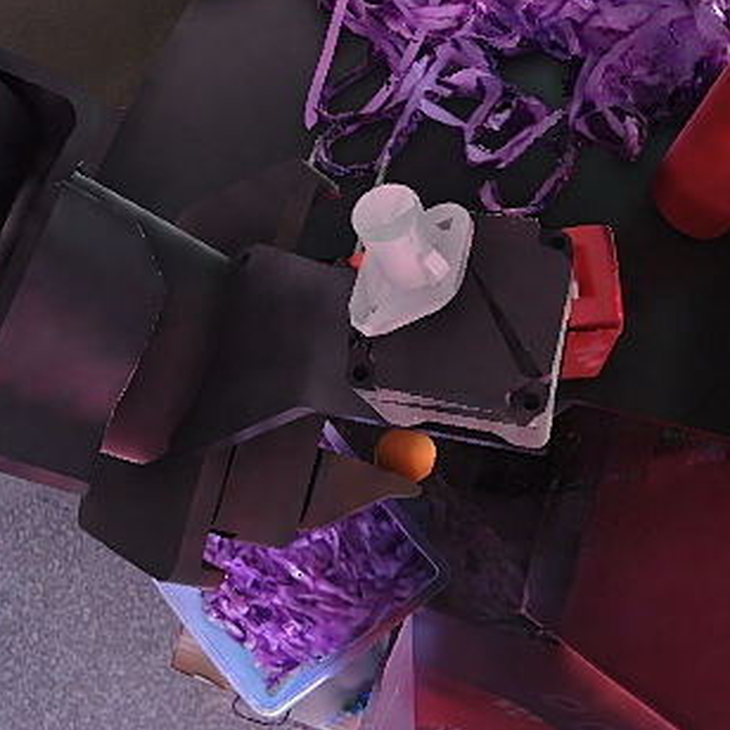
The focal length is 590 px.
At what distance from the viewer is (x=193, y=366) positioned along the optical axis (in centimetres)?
11.8

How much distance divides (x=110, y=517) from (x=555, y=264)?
12.3 cm

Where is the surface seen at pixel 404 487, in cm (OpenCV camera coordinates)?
(1.2, 3.9, 18.4)

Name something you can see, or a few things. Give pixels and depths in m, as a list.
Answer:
- translucent plastic bin (280, 702): 0.604 m

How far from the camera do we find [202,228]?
16.0cm

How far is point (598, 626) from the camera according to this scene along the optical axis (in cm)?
54.3

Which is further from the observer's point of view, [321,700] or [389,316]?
[321,700]

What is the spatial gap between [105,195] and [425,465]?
13.6 centimetres

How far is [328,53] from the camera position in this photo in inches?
16.27

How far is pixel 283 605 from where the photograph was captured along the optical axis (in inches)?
25.53

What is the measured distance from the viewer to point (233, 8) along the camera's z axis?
443 mm

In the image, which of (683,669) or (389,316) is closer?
(389,316)

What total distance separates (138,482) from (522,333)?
0.103 meters

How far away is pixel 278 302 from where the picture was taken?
0.110m

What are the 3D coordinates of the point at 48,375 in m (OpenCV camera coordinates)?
(-0.056, 0.001, 0.094)

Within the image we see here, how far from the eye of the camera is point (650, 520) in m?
0.492

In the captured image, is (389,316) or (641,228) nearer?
(389,316)

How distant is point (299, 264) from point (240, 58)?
39.8 centimetres
